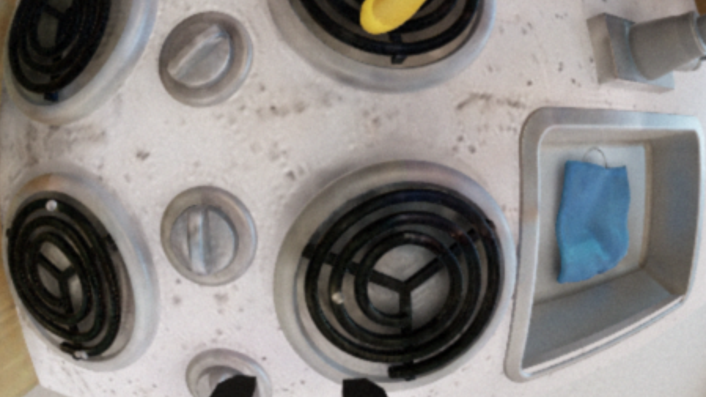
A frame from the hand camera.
In the photo, the stove knob at (x=214, y=248) is found to the left of the gripper.
Lining my fingers up with the blue cloth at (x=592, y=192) takes a sideways move of 0.246 metres right.
To be level with the stove knob at (x=214, y=248), the gripper must still advance 0.065 metres.
Before approaching the point at (x=233, y=235), the arm must first move 0.035 metres left and 0.033 metres up.
In the camera picture, the vertical way to aim at the blue cloth is up.
In the plane perpendicular to the gripper's axis, the tool must move to align with the point at (x=516, y=103) by 0.121 metres right and 0.100 metres up.
